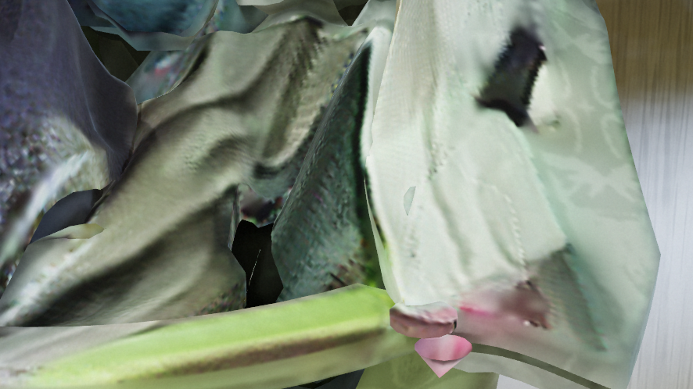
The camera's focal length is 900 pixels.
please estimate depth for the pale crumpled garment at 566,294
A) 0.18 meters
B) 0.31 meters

B) 0.31 meters

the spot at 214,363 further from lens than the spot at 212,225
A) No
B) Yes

A) No

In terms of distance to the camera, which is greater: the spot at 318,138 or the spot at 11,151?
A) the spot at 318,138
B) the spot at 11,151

A) the spot at 318,138

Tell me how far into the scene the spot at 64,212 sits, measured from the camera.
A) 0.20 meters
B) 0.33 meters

B) 0.33 meters

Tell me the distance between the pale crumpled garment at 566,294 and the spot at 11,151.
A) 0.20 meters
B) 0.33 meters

A) 0.20 meters

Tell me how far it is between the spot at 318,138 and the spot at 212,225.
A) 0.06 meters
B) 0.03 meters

A) 0.06 meters

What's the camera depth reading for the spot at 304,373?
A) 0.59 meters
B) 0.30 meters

B) 0.30 meters

